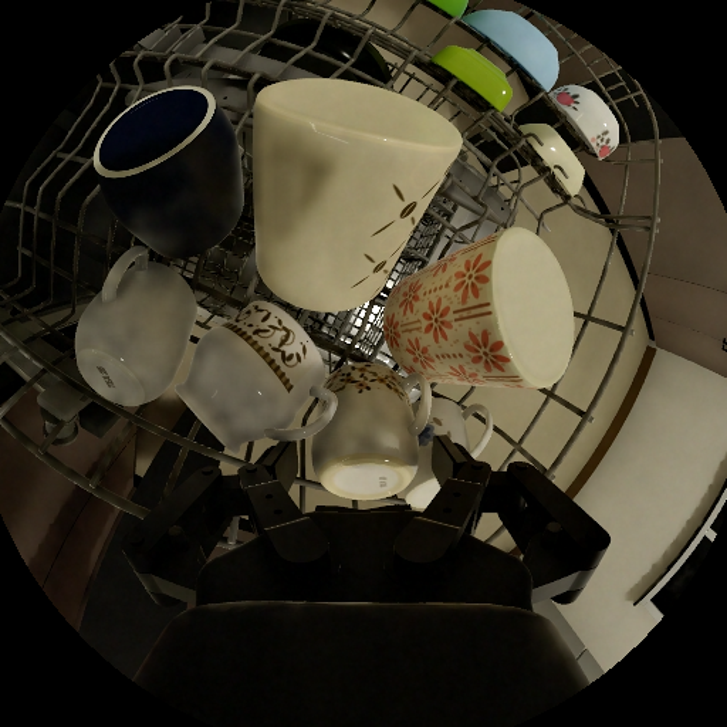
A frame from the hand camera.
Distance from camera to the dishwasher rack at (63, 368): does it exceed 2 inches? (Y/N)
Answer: Y
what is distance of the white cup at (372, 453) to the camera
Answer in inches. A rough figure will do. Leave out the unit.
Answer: 5
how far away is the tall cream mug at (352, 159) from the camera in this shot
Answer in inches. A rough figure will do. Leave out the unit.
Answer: 2
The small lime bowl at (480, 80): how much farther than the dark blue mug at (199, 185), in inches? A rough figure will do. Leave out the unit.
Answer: 1
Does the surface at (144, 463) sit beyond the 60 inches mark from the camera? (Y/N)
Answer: N
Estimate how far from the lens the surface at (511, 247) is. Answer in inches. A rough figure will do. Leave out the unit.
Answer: 4
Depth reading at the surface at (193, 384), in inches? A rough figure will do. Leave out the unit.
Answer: 4
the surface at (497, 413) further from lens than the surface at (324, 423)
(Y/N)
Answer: Y
